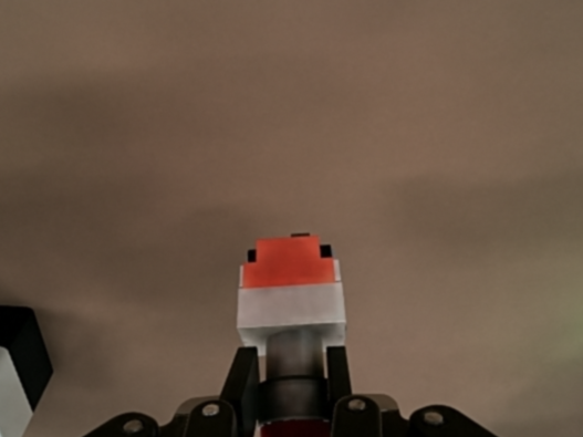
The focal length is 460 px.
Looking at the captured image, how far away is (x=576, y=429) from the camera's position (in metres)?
0.385

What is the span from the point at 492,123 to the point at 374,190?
0.230 feet

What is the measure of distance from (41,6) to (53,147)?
6.9 centimetres

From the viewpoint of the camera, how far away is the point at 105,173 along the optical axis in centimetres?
25.2

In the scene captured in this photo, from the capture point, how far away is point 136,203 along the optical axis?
0.860 feet

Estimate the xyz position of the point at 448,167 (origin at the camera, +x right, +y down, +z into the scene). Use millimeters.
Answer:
(86, -28, 250)

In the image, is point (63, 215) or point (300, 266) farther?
point (63, 215)

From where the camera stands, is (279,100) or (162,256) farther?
(162,256)

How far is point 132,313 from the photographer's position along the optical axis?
12.15 inches

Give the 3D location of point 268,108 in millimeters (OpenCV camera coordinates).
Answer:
(-12, -55, 232)

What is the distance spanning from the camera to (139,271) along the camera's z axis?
289 mm

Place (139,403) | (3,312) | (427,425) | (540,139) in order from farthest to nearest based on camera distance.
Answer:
(139,403)
(3,312)
(540,139)
(427,425)

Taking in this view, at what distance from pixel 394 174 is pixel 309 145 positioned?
0.050 m

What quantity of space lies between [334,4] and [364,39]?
0.021 meters

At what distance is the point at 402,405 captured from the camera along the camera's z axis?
1.198 feet

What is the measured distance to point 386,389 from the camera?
1.162 ft

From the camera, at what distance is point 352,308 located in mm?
307

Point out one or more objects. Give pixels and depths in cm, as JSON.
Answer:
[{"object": "red button switch", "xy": [293, 301], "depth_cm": 16.3}]
